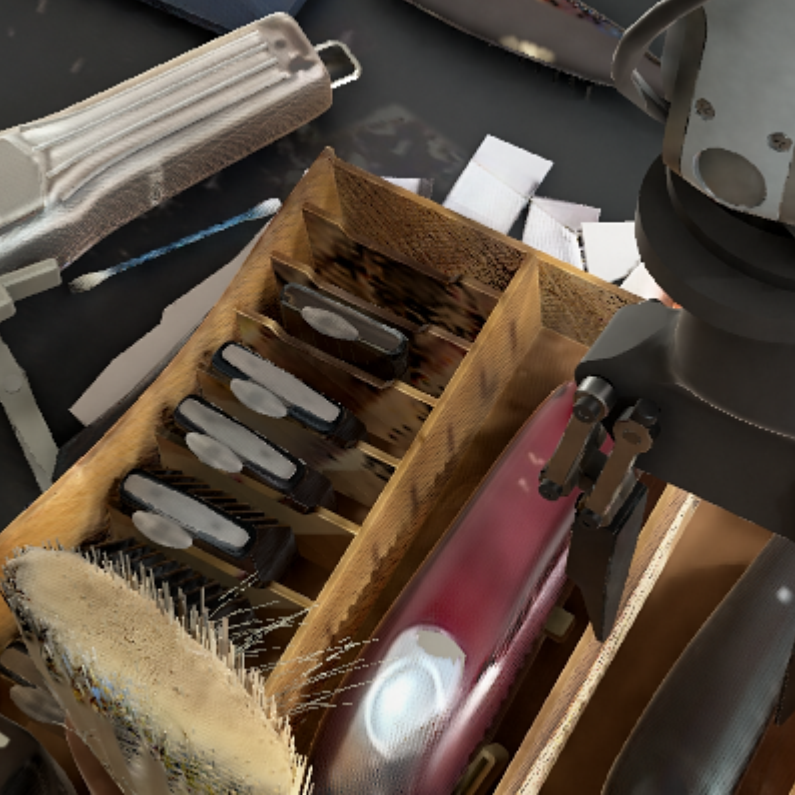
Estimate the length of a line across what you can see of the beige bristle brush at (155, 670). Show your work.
Actual size ≈ 4.7 cm
Endpoints: (64, 712), (227, 639)
Size in pixels = √((227 − 64)² + (712 − 639)²) = 179 px
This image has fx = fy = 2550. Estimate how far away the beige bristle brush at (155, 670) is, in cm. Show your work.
Distance from the camera = focal length × actual size ÷ size in pixels = 2550 × 4.7 ÷ 179 = 67.0 cm
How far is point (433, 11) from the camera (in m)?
0.942
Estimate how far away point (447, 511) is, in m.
0.860
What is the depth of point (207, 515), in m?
0.799
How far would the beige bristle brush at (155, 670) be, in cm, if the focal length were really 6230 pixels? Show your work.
Distance from the camera = focal length × actual size ÷ size in pixels = 6230 × 4.7 ÷ 179 = 163.6 cm
